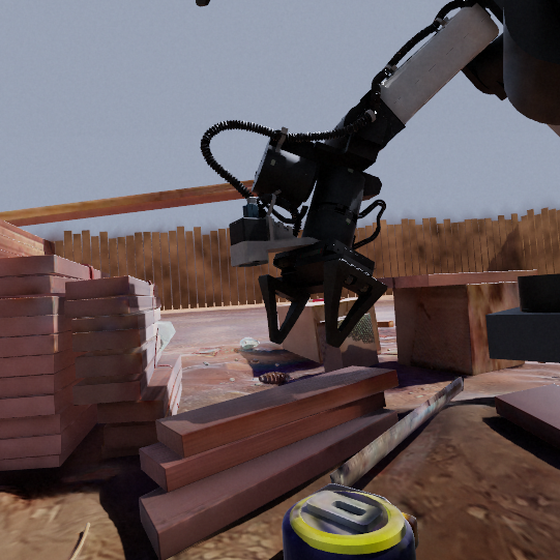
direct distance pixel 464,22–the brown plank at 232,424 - 528 mm.
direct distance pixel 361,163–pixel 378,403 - 264 mm.
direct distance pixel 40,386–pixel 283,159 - 340 mm.
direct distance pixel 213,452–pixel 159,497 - 51 mm.
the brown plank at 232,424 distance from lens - 325 mm.
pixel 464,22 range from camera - 499 mm.
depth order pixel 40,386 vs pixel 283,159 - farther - Pixel 283,159.
